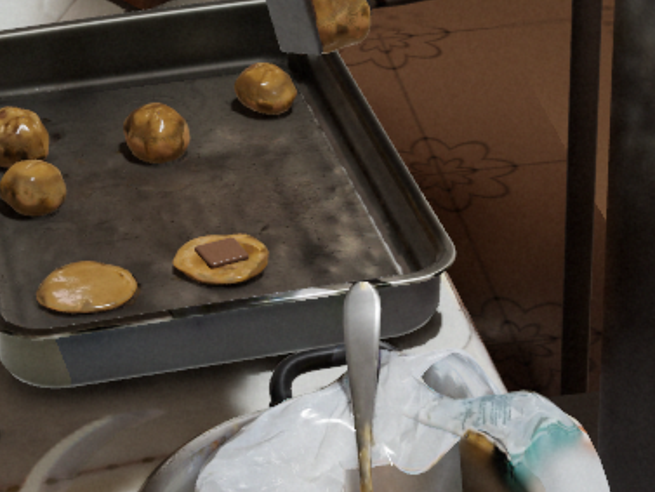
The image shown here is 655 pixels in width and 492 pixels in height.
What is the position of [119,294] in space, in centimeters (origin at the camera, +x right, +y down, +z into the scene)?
(-13.3, 3.1, 154.7)

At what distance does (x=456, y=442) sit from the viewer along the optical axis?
1.270m

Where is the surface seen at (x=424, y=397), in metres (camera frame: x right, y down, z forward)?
(0.052, 0.080, 1.288)

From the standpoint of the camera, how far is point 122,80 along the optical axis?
181.6cm

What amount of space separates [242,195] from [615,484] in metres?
0.359

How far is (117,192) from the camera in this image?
1.674 meters

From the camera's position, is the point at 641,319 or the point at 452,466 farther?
the point at 641,319

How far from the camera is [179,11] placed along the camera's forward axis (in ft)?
5.925

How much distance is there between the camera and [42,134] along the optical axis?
1.701m

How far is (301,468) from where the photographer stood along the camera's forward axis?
1.254 metres

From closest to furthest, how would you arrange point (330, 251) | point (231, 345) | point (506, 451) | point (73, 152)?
point (506, 451) < point (231, 345) < point (330, 251) < point (73, 152)

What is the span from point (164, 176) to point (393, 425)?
1.503 feet

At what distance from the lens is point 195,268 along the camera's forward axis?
156.9 cm

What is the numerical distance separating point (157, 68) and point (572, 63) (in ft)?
2.034

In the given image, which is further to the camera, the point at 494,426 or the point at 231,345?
the point at 231,345

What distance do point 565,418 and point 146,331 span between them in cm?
30.4

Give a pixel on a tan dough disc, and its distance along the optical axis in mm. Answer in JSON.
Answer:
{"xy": [233, 263], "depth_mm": 1571}

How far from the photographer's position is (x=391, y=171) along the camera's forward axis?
62.76 inches
